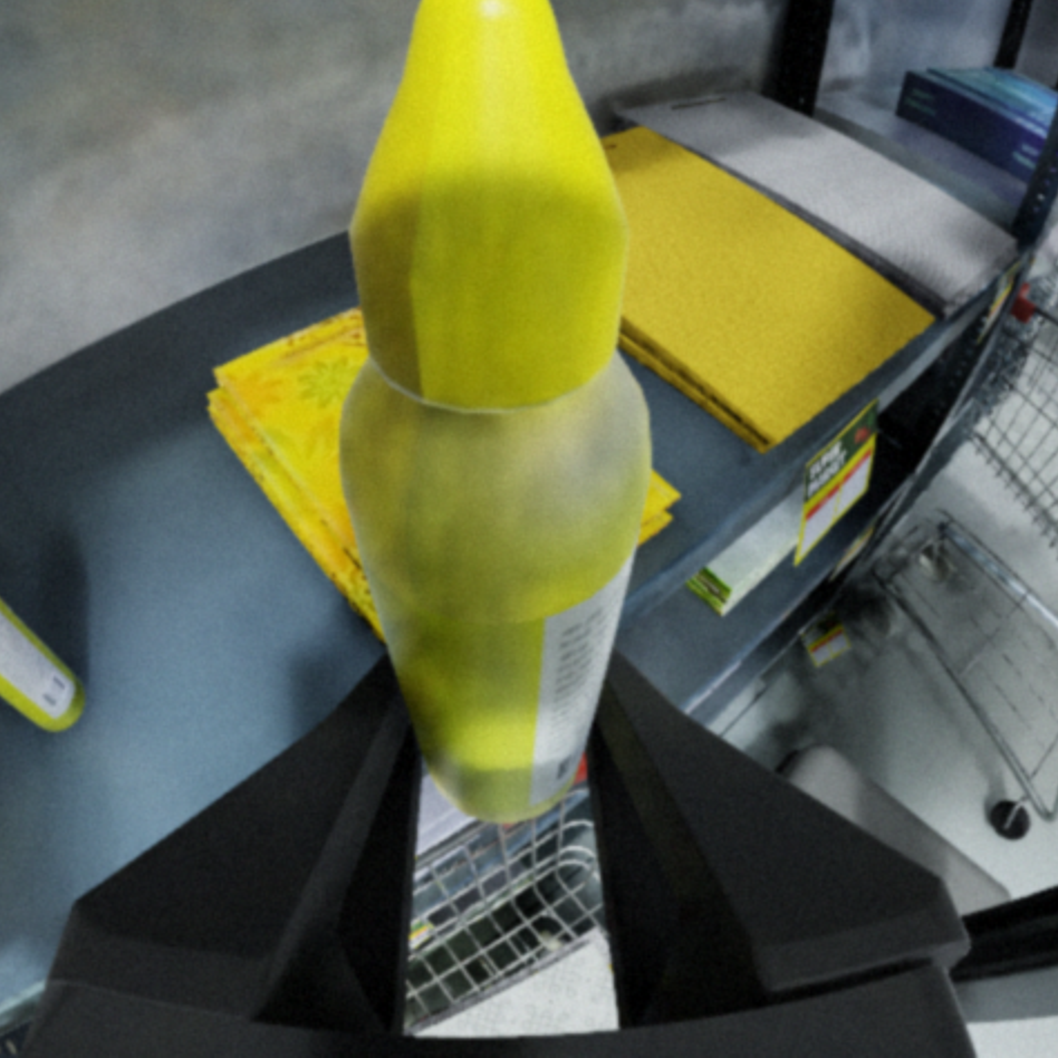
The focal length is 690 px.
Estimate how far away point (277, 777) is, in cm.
6.6
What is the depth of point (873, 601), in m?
1.208
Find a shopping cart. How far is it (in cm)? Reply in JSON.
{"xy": [934, 568], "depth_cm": 128.9}
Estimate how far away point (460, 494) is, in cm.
5.0
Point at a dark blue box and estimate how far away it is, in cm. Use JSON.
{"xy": [1010, 132], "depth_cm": 62.6}
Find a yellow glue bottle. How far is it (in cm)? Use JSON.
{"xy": [503, 722], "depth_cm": 7.7}
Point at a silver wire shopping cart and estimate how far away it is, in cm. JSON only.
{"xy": [449, 844], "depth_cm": 32.9}
